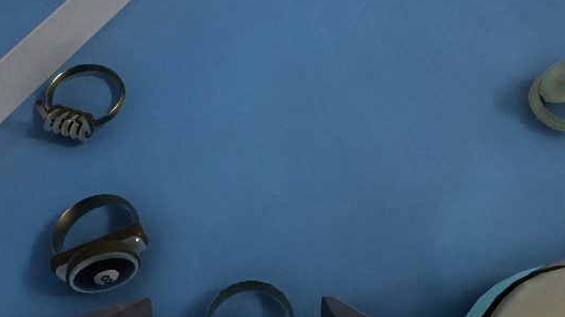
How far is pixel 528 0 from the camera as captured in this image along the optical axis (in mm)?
133

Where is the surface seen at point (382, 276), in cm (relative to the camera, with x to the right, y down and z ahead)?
(2.3, 2.8, 10.4)

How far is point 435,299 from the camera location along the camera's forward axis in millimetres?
102

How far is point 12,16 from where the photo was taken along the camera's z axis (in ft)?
0.371

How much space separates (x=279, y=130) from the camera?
0.118m

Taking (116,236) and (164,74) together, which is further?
(164,74)

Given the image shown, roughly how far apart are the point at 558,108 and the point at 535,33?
0.96 inches

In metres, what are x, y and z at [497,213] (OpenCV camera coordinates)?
(0.053, 0.014, 0.109)

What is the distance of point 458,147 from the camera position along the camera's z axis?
11.6 centimetres

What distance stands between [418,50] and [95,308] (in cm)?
10.7

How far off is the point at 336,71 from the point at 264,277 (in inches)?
2.33

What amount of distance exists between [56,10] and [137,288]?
0.235 ft

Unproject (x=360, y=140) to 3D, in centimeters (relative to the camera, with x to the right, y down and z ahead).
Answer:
(2.0, -0.5, 11.7)

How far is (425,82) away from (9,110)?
111 mm

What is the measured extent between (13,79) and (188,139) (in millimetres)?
46

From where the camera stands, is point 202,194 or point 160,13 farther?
point 160,13

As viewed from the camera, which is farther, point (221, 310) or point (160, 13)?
point (160, 13)

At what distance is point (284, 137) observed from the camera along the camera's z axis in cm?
11.8

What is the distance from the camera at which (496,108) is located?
12.0cm

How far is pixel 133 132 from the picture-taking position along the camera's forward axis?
11.9cm

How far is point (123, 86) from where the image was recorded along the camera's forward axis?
121 millimetres
